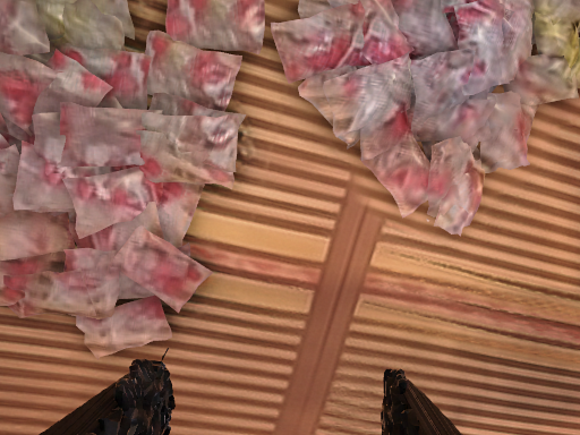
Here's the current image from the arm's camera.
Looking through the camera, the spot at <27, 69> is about 20 centimetres away.
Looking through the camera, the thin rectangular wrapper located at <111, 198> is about 22 centimetres away.
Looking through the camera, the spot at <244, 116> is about 24 centimetres away.
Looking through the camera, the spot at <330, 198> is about 26 centimetres away.
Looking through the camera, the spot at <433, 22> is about 23 centimetres away.
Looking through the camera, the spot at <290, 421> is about 29 centimetres away.
